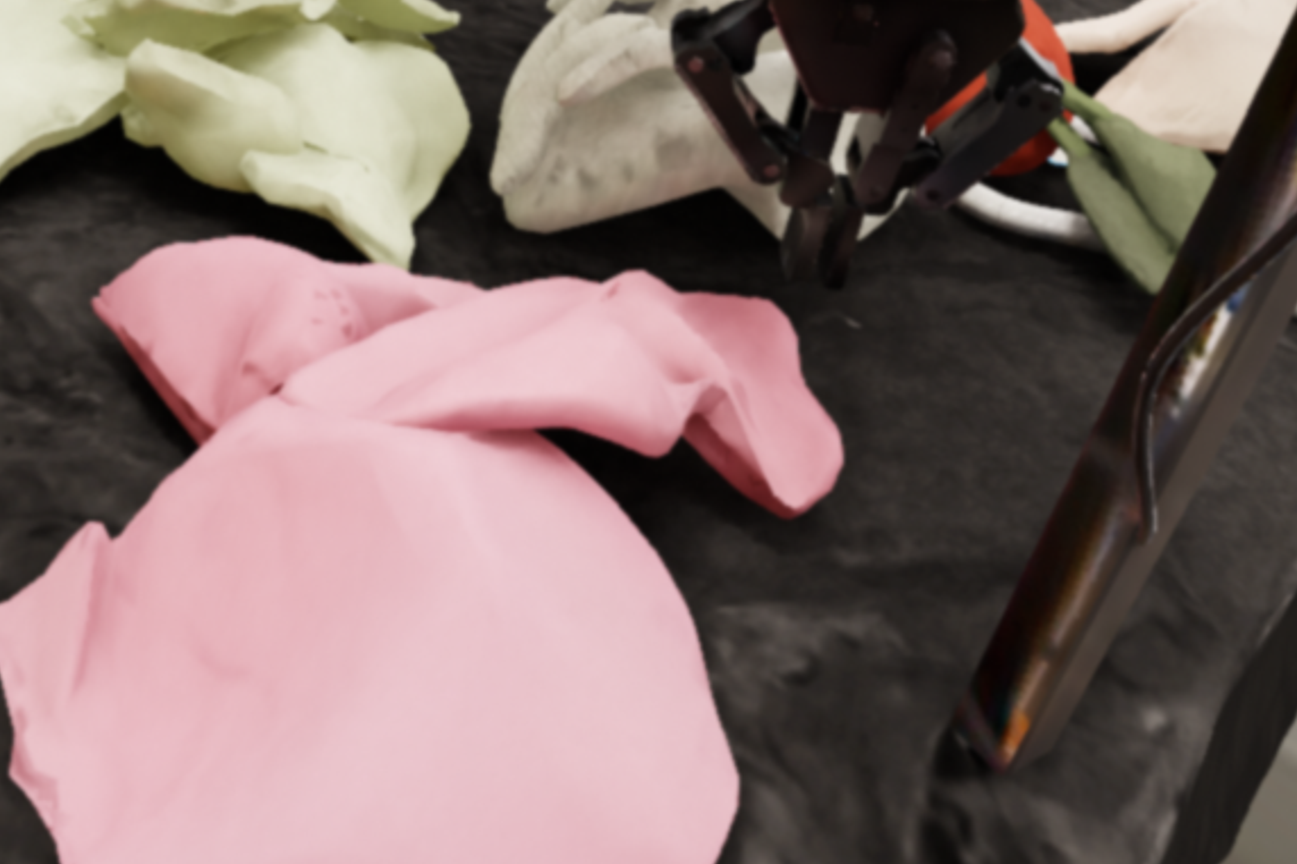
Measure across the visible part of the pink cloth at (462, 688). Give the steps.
Physical span ≈ 18.5 cm
Endpoints: (52, 563), (736, 773)
Apparent span = √((736 − 52)² + (773 − 563)²) = 716 px
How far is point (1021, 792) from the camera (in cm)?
44.6
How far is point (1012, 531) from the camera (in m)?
0.539
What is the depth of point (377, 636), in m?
0.382
